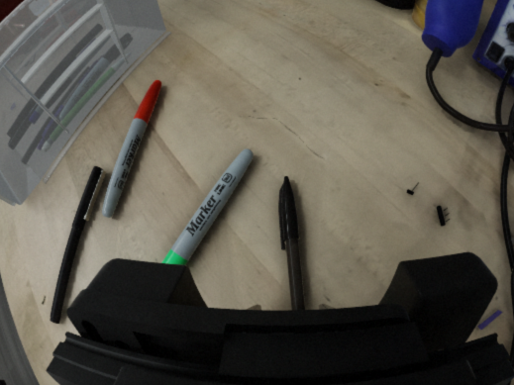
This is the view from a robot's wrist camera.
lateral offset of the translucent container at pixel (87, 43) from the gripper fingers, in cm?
19.1 cm to the left
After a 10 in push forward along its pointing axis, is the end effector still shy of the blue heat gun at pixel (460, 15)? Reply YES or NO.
NO
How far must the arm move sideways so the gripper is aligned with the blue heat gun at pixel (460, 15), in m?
0.140 m to the right
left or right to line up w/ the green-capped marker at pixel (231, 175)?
left
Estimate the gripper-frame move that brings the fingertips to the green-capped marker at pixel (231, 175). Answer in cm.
4.1 cm to the left / 5.6 cm up / 6.4 cm forward
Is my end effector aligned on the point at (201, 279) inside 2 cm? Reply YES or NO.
NO
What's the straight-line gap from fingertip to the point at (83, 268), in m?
about 0.160 m
